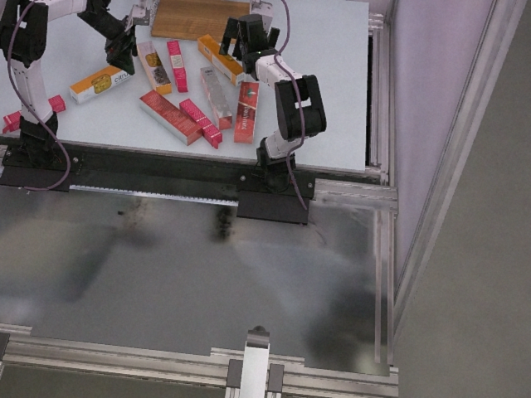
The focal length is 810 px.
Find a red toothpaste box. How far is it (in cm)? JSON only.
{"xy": [164, 110], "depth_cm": 219.4}
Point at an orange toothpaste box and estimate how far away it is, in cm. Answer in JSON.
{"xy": [110, 73], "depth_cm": 226.5}
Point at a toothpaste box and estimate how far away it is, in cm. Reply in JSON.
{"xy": [217, 106], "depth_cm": 219.4}
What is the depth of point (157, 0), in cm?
253.8
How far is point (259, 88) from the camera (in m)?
2.318
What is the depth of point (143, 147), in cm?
216.0
